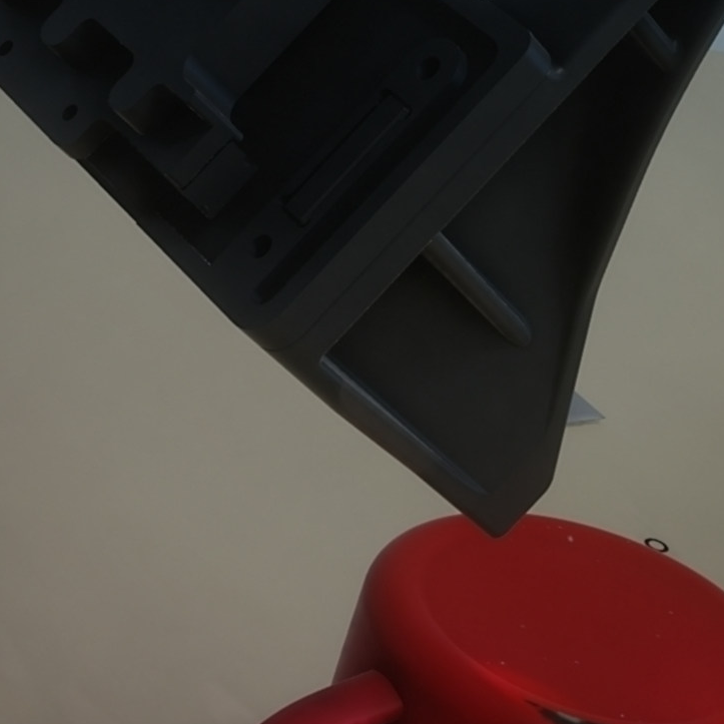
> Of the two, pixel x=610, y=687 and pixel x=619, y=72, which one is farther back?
pixel x=610, y=687
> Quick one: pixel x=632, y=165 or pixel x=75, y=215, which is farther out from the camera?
pixel x=75, y=215
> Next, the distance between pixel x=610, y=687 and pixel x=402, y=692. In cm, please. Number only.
3.6
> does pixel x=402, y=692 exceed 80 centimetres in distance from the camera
No.
